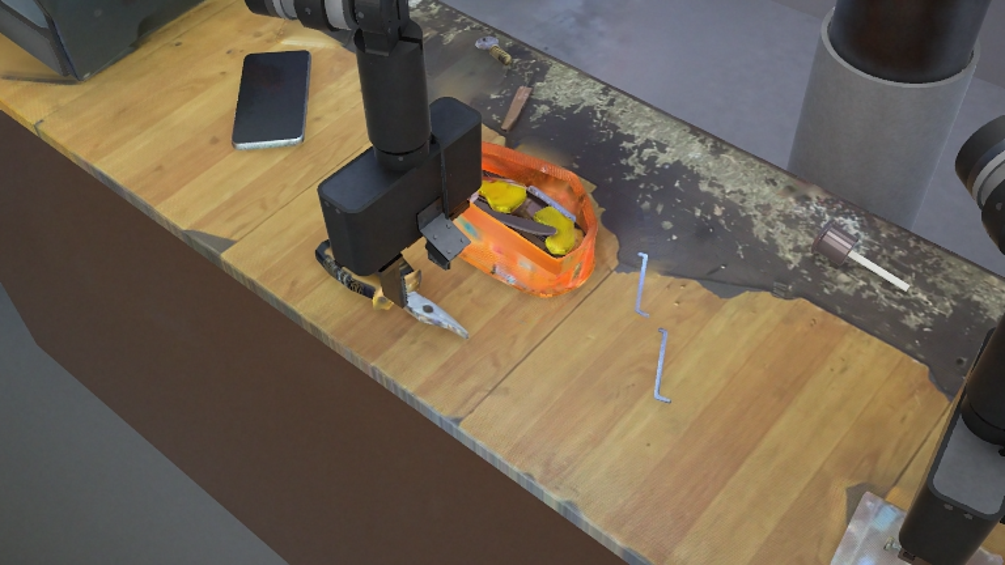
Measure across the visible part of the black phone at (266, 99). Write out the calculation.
True size ≈ 7.8 cm
Edges: (238, 97), (307, 103)
Size in the image = √((307 − 238)² + (103 − 97)²) = 69 px
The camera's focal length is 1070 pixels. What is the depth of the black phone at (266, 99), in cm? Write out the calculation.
Depth = focal length × true size ÷ size in the image = 1070 × 7.8 ÷ 69 = 121.0 cm
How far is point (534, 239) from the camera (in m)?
1.01
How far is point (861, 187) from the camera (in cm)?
130.6
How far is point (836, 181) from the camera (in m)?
1.32
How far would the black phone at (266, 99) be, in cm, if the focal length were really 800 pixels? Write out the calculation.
Depth = focal length × true size ÷ size in the image = 800 × 7.8 ÷ 69 = 90.4 cm
